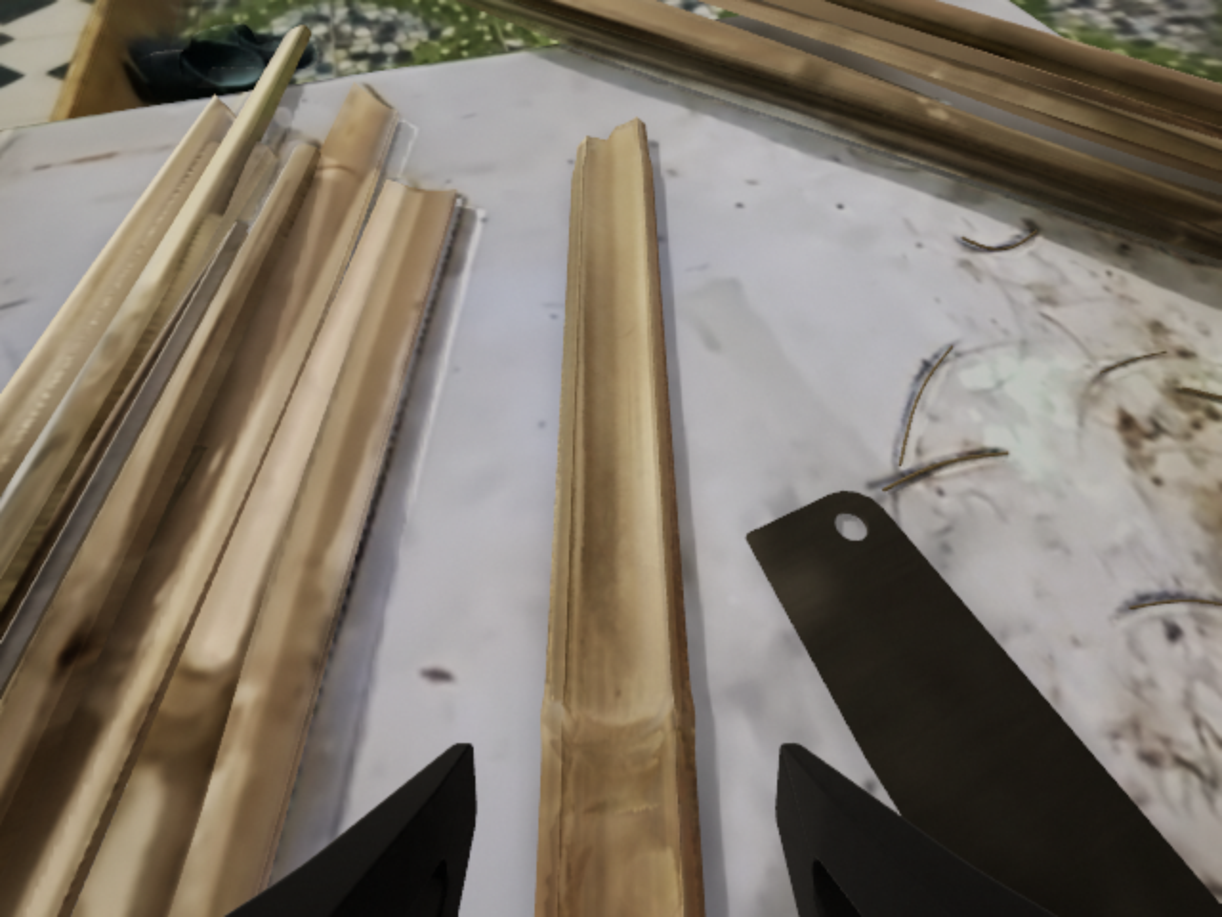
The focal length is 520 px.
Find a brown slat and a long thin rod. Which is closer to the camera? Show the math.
Brown slat: at (905, 58), depth ≈ 24.8 cm
Long thin rod: at (191, 224), depth ≈ 22.4 cm
Depths: 22.4 < 24.8
Answer: long thin rod
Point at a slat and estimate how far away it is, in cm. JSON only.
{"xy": [189, 725], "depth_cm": 13.5}
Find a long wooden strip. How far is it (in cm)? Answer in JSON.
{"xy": [650, 864], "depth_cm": 12.4}
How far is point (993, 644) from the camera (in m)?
0.147
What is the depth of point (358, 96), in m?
0.285
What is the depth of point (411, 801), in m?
0.062
